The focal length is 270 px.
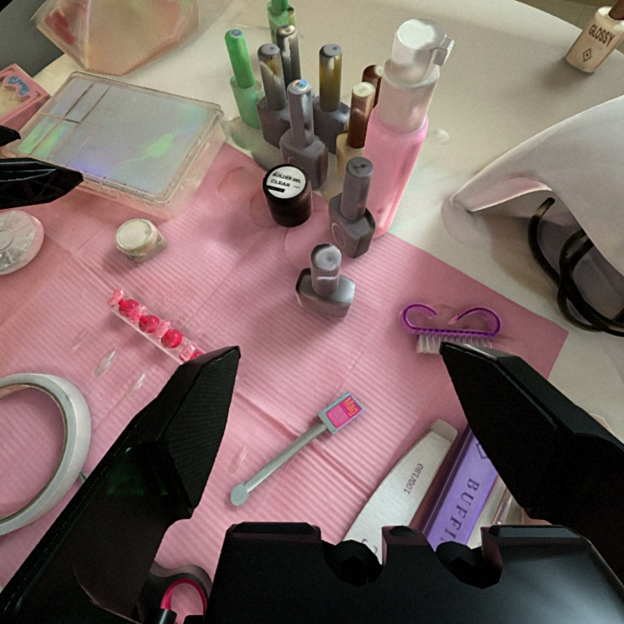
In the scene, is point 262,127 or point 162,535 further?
point 262,127

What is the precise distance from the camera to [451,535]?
0.144m

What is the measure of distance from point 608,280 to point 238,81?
0.323m

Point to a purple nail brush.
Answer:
(425, 342)

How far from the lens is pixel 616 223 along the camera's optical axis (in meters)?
0.122

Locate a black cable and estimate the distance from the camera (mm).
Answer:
[586,313], 169 mm

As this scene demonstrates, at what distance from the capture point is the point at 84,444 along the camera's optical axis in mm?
174

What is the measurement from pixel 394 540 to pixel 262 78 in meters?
0.259

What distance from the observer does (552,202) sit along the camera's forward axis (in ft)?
0.670

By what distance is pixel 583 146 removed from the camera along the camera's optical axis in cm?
13.2

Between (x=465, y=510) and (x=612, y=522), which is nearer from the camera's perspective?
(x=612, y=522)

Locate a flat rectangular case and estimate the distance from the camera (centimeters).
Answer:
(155,127), 22.4 centimeters

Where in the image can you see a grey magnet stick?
[332, 422]

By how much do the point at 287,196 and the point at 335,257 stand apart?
0.088m

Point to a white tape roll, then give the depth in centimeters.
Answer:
[57, 388], 17.9 centimeters

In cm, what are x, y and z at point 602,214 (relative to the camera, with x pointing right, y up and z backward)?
(13.7, 4.6, -12.5)

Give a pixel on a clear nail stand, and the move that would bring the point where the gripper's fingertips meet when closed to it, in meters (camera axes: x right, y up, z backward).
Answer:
[163, 340], offset (-0.113, -0.004, -0.076)

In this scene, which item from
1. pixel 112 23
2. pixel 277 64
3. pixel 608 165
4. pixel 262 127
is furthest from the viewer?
pixel 112 23

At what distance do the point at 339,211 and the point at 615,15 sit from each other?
301 millimetres

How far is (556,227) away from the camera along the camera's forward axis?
0.676 ft

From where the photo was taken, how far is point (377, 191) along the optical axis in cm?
17.2

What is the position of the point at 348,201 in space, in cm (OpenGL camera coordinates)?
(2.2, 6.8, -16.4)

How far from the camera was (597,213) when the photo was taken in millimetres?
127
